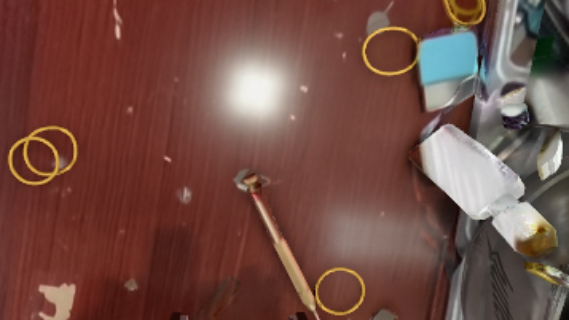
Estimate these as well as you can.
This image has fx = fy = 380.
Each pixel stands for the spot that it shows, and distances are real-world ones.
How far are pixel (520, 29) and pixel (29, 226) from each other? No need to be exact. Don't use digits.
Thirty-four centimetres

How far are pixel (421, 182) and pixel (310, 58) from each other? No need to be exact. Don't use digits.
Eleven centimetres

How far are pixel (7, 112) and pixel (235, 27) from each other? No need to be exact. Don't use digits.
Sixteen centimetres

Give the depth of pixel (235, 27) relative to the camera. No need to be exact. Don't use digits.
Twenty-four centimetres

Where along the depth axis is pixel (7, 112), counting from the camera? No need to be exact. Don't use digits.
Twenty-one centimetres

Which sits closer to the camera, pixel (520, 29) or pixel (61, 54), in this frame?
Pixel (61, 54)

